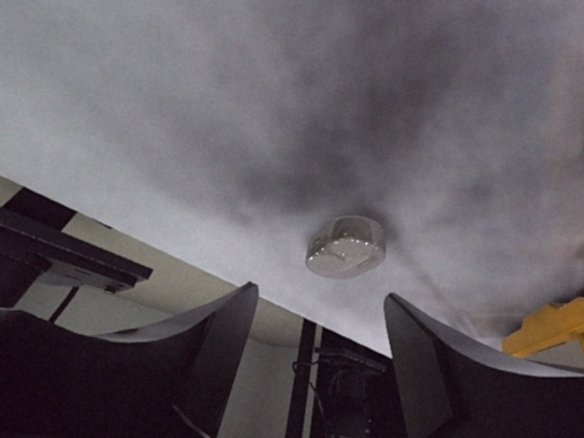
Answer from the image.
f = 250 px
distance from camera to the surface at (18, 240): 22.9 cm
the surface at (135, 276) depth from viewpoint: 28.1 cm
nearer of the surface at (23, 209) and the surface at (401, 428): the surface at (23, 209)
